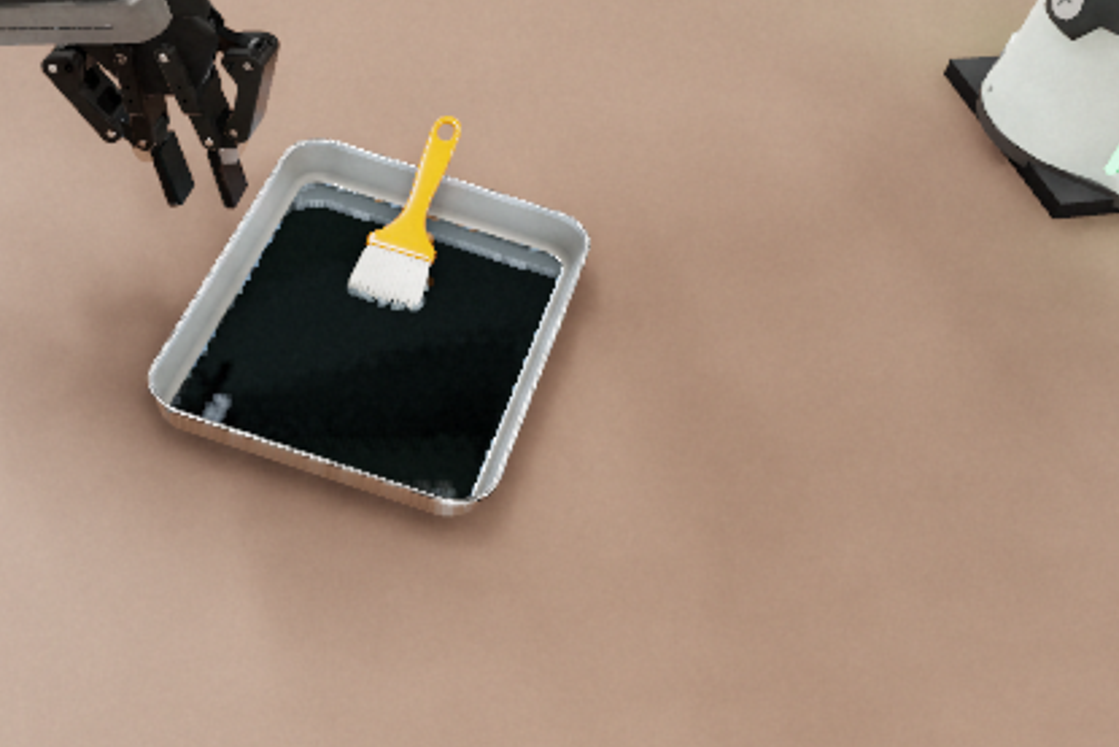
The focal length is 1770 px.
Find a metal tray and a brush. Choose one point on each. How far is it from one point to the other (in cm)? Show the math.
Metal tray: pixel (354, 392), depth ~ 102.7 cm
Brush: pixel (403, 260), depth ~ 109.6 cm
Offset in the image plane ~ 8.8 cm
Depth offset = 109.6 - 102.7 = 6.9 cm
Total distance = sqrt(offset in the image plane**2 + depth offset**2) = sqrt(8.8**2 + 6.9**2) = 11.2 cm
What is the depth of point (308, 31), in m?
1.265
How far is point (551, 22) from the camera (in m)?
1.319
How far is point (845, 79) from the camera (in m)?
1.329
